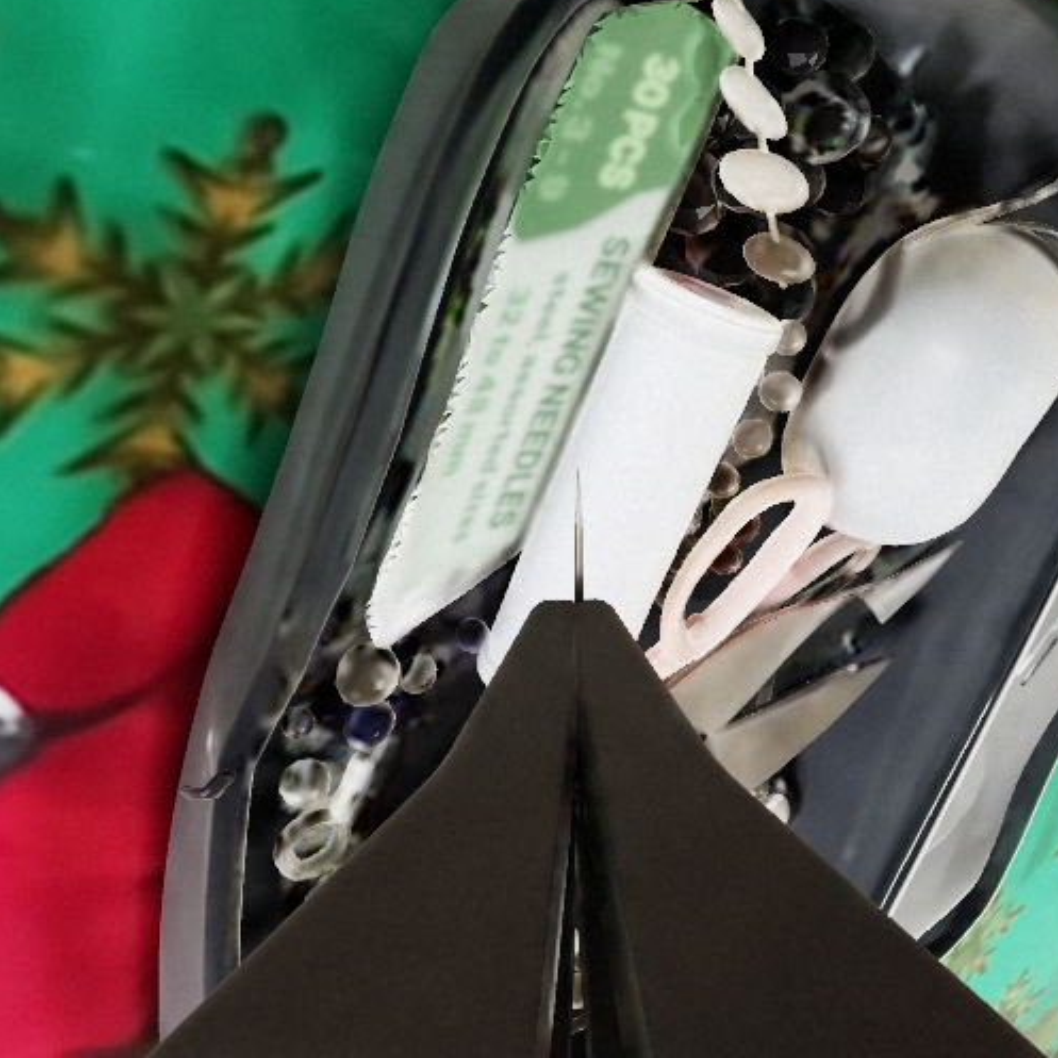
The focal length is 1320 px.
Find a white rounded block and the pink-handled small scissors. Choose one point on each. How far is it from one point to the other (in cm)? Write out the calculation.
White rounded block: at (918, 465), depth ≈ 17.9 cm
Pink-handled small scissors: at (765, 575), depth ≈ 18.3 cm
Offset in the image plane ≈ 2.5 cm
Depth offset = 18.3 - 17.9 = 0.4 cm
Straight-line distance = √(offset in the image plane² + depth offset²) = √(2.5² + 0.4²) = 2.5 cm
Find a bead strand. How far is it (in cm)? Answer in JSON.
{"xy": [778, 184], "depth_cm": 14.9}
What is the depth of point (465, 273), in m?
0.16
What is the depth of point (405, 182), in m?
0.13
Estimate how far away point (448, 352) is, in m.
0.16
